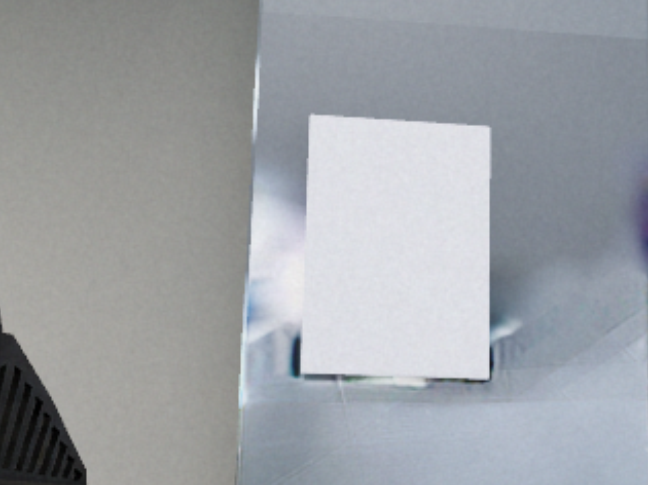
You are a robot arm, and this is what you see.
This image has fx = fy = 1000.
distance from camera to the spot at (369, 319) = 31 in.
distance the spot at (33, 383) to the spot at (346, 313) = 24 in.
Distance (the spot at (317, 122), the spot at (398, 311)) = 7 in.
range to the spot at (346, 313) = 31 in.
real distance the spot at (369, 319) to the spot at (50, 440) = 24 in.
